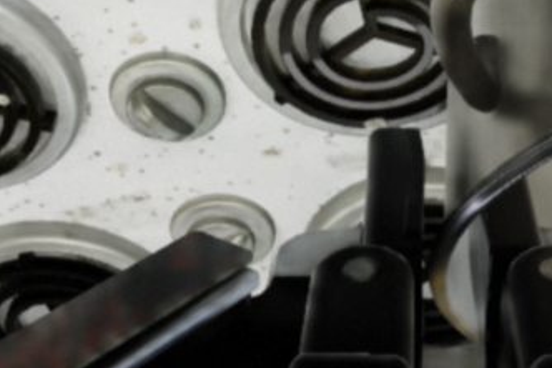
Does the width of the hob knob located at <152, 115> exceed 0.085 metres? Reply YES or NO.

NO.

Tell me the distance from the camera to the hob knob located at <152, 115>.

Approx. 0.541 metres.

